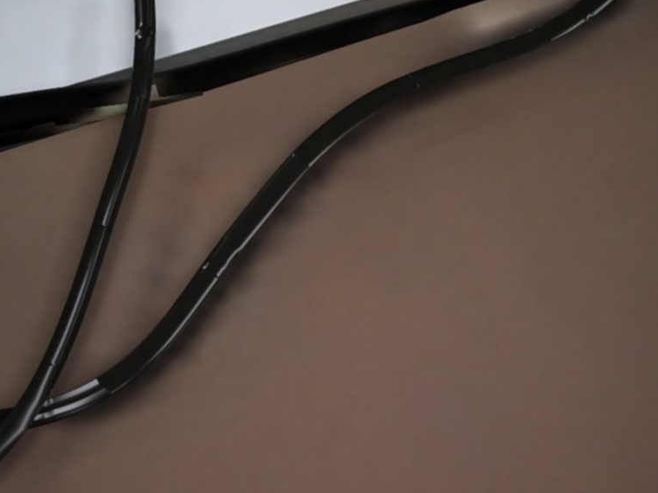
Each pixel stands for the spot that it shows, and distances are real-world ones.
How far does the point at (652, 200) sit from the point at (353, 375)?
3.4 in
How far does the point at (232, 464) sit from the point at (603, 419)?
3.3 in
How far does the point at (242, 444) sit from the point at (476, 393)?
2.1 in
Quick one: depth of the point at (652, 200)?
17.1 in
